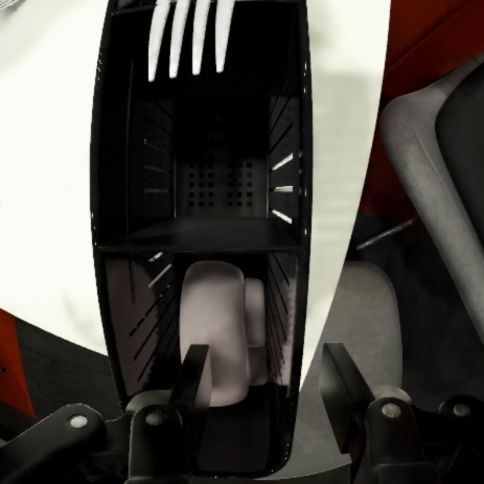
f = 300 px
I need to move sideways to line up with the spot at column 147, row 202, and the move is 4.8 centimeters to the left.
Relative to the gripper, the spot at column 48, row 60 is on the left.
Right now, the spot at column 240, row 308 is 2.4 centimeters from the gripper tips.
In tool coordinates, the vertical delta from the gripper's pointing axis to the spot at column 147, row 202 is 6.0 centimeters up.
In the gripper frame, the spot at column 48, row 60's up/down displacement from the approach line is 17.8 centimeters up.
The axial distance from the jaws to the spot at column 48, row 60 is 9.3 centimeters.
